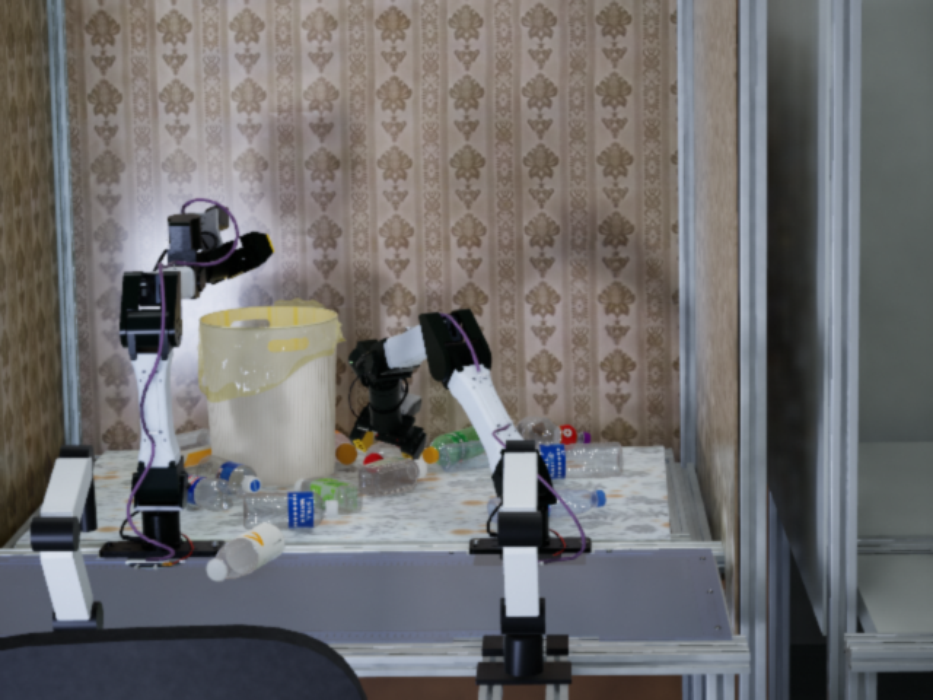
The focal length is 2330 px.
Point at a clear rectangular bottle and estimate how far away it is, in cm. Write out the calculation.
Position in the image: (391, 473)
Opposite edges: (385, 459), (393, 494)
Apparent span = sqrt((393 - 385)^2 + (494 - 459)^2) = 36 px
True span ≈ 6.4 cm
Depth = focal length * true span / apparent span = 2330 * 6.4 / 36 = 414.2 cm
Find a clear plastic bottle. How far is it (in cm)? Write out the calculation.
Position in the image: (260, 506)
Opposite edges: (243, 510), (326, 510)
Apparent span = 326 - 243 = 83 px
True span ≈ 14.0 cm
Depth = focal length * true span / apparent span = 2330 * 14.0 / 83 = 393.0 cm
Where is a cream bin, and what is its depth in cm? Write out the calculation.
Position in the image: (261, 404)
Opposite edges: (207, 395), (334, 390)
Apparent span = sqrt((334 - 207)^2 + (395 - 390)^2) = 127 px
True span ≈ 24.0 cm
Depth = focal length * true span / apparent span = 2330 * 24.0 / 127 = 440.3 cm
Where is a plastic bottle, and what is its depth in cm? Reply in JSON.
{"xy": [566, 460], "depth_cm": 426.7}
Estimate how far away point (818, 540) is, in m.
3.607
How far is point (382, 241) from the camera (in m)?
4.552
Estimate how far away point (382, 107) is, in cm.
450.7
